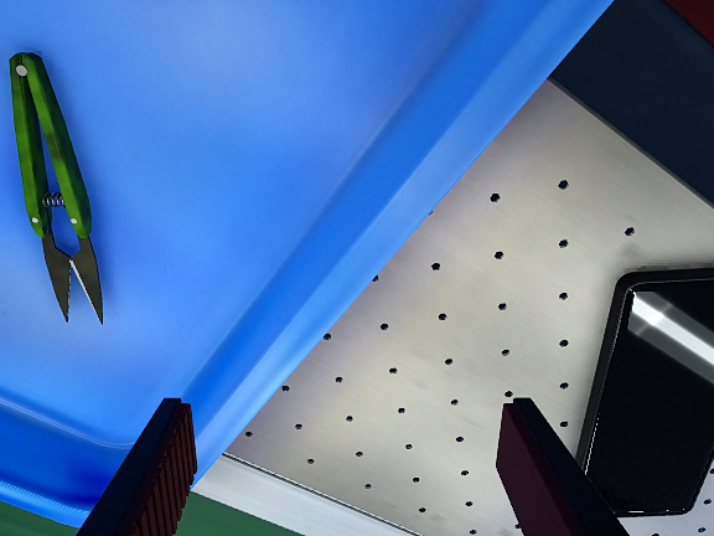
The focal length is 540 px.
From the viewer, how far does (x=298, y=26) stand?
19.0cm

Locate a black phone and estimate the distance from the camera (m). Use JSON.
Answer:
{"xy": [710, 324], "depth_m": 0.254}

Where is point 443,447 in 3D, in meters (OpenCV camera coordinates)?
(0.048, 0.100, 0.304)

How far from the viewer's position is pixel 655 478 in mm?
307

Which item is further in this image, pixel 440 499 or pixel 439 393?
pixel 440 499

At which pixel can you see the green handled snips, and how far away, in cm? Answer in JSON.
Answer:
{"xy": [41, 107], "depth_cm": 19.0}

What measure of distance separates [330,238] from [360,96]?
5.5 centimetres

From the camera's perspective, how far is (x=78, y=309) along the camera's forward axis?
0.245m

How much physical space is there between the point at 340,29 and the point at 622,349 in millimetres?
192

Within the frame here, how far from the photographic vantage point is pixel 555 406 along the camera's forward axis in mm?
291

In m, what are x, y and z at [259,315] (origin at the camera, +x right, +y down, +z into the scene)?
(-0.043, 0.021, 0.237)

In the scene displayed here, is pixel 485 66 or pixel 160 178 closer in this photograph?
pixel 485 66

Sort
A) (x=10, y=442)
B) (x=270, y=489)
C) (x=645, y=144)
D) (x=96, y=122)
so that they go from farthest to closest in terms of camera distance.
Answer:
(x=645, y=144) → (x=270, y=489) → (x=10, y=442) → (x=96, y=122)

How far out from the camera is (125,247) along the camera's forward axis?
230mm

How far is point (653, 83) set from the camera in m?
0.924

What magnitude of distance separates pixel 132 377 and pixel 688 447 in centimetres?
29.4

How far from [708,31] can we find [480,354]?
2.797 ft

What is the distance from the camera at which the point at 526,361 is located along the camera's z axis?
275mm

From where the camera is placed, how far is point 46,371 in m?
0.263
